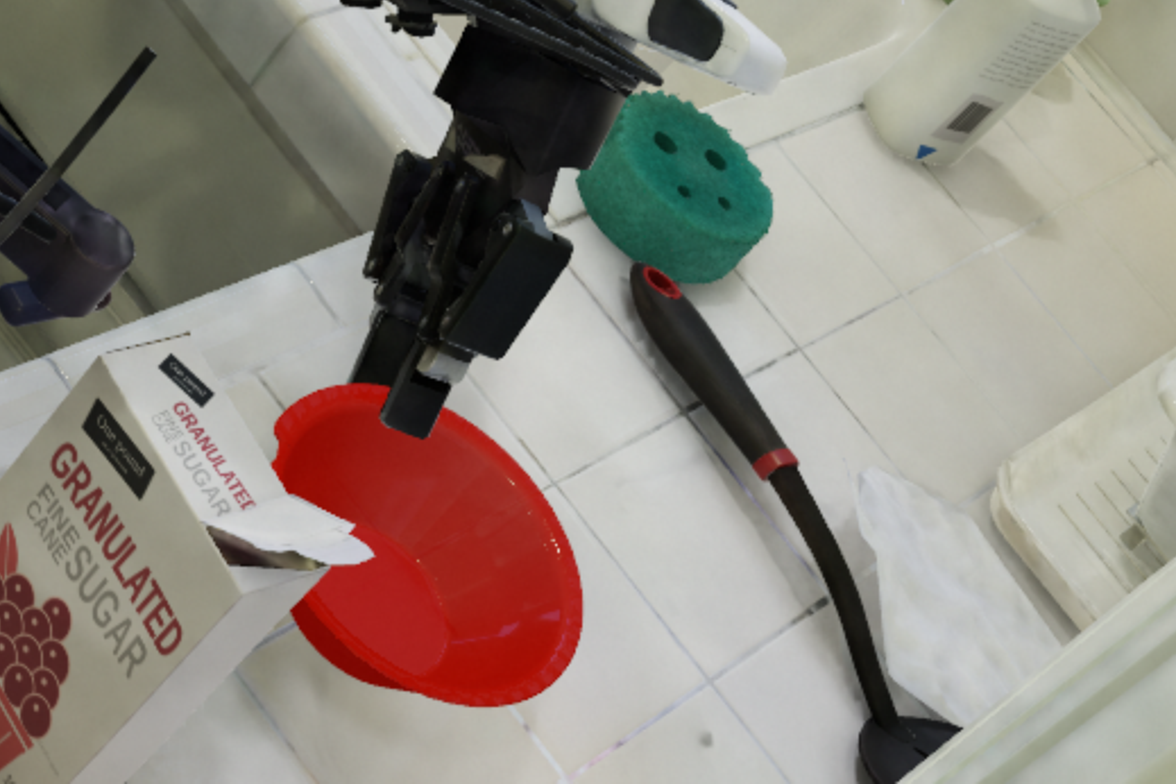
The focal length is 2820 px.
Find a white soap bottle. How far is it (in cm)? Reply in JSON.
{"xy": [1002, 55], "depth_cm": 155.8}
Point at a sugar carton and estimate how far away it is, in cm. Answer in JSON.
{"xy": [78, 585], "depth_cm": 92.7}
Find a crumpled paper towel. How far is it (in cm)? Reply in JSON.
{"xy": [930, 585], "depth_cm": 134.1}
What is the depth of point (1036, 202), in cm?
167.1
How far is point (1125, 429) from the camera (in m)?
1.556
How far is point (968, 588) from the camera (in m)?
1.378
